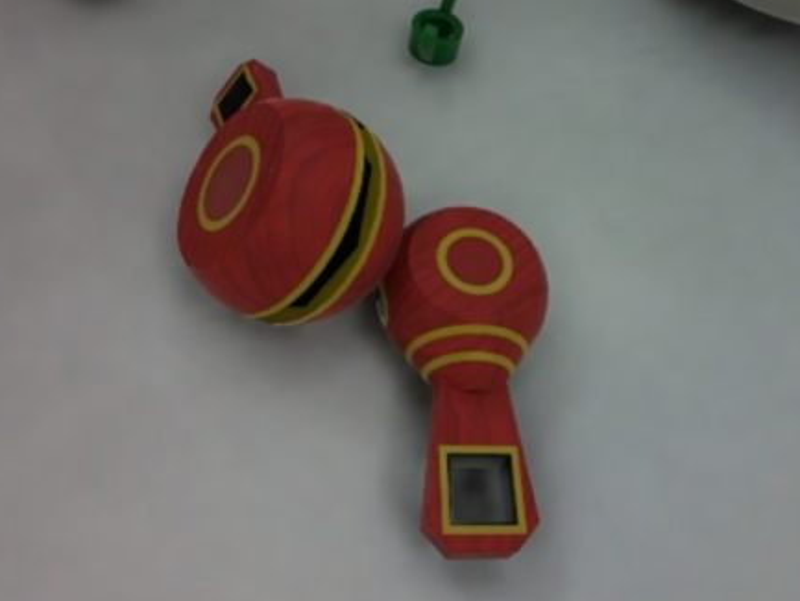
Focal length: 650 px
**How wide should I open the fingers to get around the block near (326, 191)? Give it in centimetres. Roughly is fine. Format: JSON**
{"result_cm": 5}

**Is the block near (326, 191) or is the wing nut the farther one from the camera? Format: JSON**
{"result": "wing nut"}

